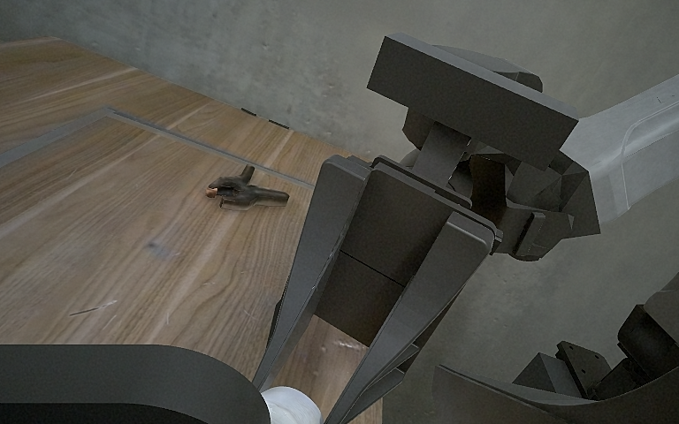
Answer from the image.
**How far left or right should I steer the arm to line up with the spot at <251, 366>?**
left by 7.4 cm

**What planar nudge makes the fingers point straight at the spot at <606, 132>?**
right by 18.1 cm, up by 2.3 cm

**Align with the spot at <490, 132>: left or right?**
right

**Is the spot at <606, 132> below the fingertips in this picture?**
no

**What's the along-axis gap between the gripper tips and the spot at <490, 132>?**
9.0 cm

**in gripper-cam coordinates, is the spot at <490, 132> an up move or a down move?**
up

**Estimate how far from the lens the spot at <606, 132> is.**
27.9 cm

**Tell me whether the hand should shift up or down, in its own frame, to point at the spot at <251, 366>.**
down

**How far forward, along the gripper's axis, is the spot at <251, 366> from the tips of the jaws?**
17.5 cm

